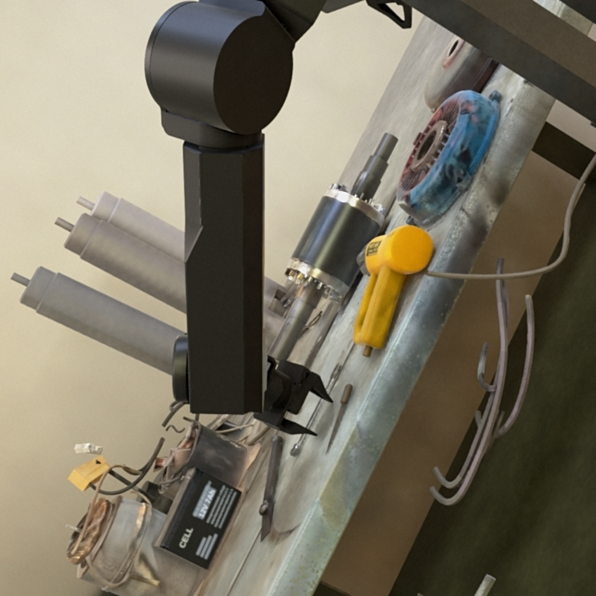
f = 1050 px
Tell me how far into the scene the motor rotor @ x=333, y=252 sits, measured from the camera. Answer in feet.
Roughly 6.1 feet.

How far does the camera sit from the yellow heat gun @ x=389, y=269? Answer in feet.
Close to 5.2 feet.

What's the as-the-crow-flies distance from the dark scraper @ x=267, y=517 to the black battery @ x=209, y=508? Answer in feet.
Close to 0.7 feet.

Which is the closer of the two, the dark scraper @ x=267, y=517 or the tall grey metal cylinder @ x=123, y=255?
Closer: the dark scraper

Of the black battery @ x=209, y=508 and point x=506, y=171, which is a longer way from the camera?
The black battery @ x=209, y=508 is deeper.

I'd like to know the distance between the tall grey metal cylinder @ x=123, y=255 and the motor rotor @ x=333, y=252. Answer in feet.
approx 1.5 feet

